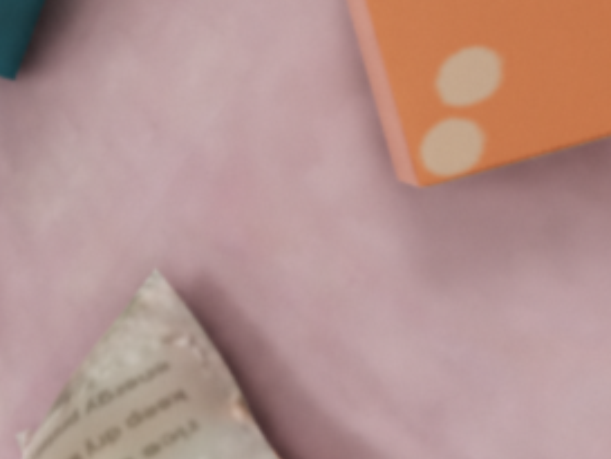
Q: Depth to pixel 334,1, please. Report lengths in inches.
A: Its depth is about 4.4 in.
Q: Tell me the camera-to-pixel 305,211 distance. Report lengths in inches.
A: 5.0 in from the camera.
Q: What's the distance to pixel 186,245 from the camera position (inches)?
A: It's about 5.3 in away.
